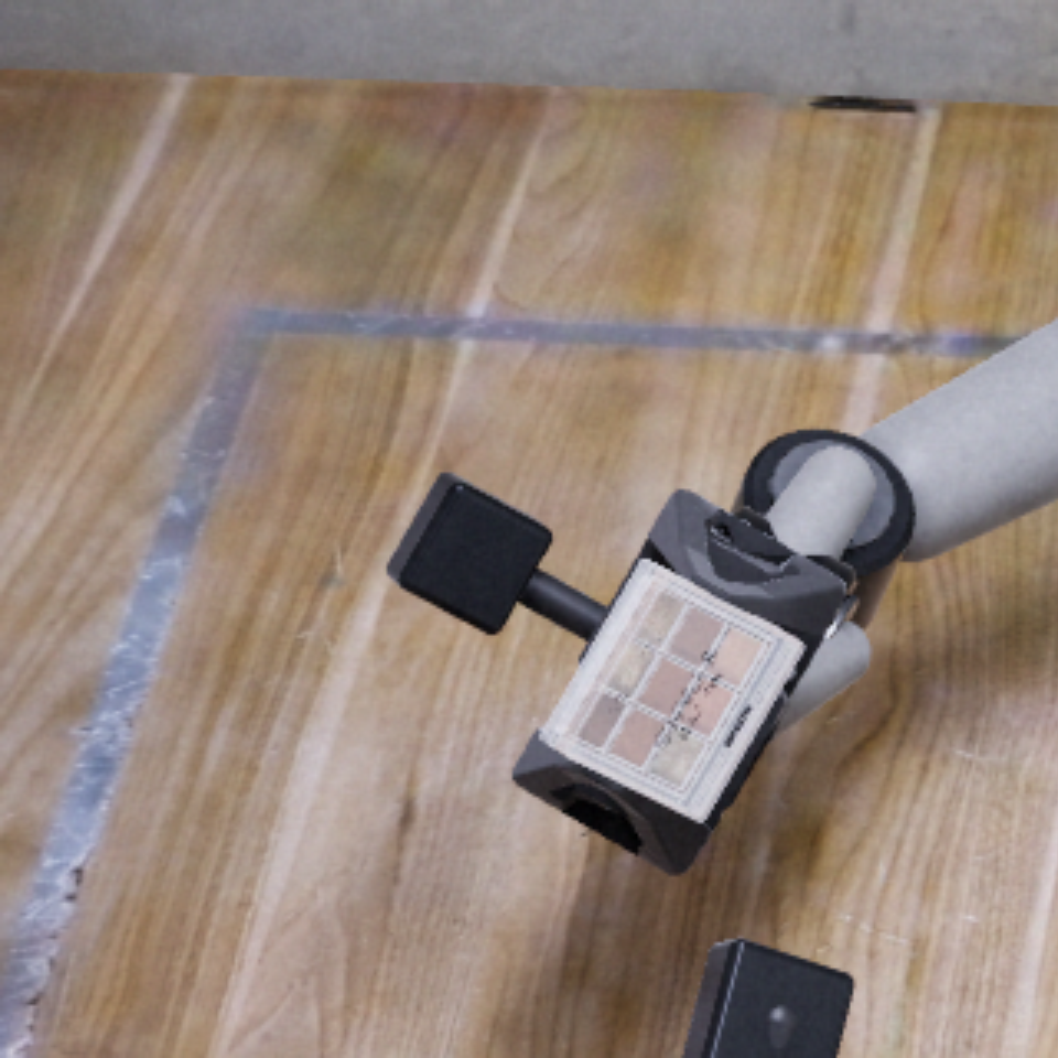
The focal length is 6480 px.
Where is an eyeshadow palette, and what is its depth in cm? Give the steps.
Location: (672, 643)
Endpoints: (620, 783), (721, 601)
Size in the image = √((721 − 620)² + (783 − 601)²) = 208 px
Physical size ≈ 6.7 cm
Depth = focal length × physical size ÷ size in the image = 6480 × 6.7 ÷ 208 = 208.7 cm
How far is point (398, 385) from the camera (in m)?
2.71
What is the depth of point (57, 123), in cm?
292.2
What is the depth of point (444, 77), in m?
2.96
